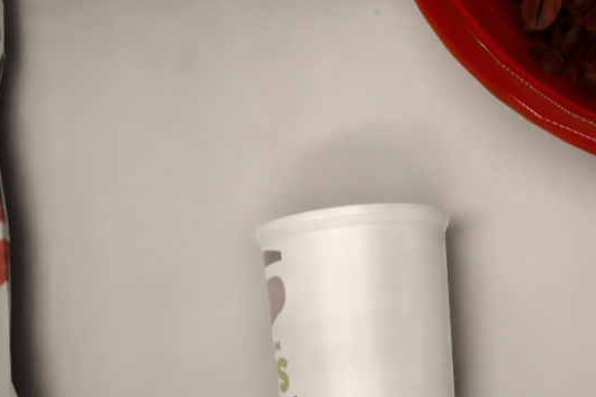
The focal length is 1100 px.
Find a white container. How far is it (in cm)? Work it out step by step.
Location: (353, 265)
Edge pixels: (269, 309), (448, 303)
Size in the image = sqrt((448 - 269)^2 + (309 - 303)^2) = 179 px
Real size ≈ 4.0 cm
Depth = focal length * real size / size in the image = 1100 * 4.0 / 179 = 24.6 cm
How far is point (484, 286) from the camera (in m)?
0.270
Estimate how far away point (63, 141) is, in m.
0.300
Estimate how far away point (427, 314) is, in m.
0.238
